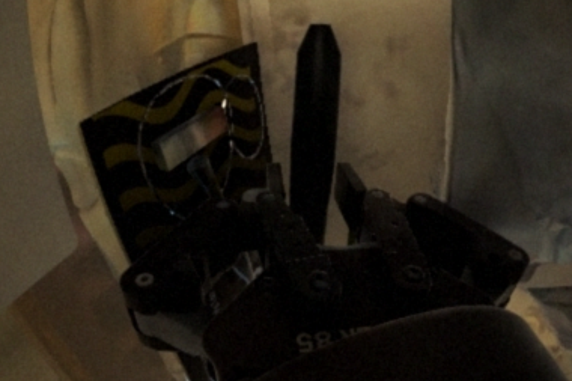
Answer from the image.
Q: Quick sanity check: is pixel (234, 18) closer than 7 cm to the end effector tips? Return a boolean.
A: False
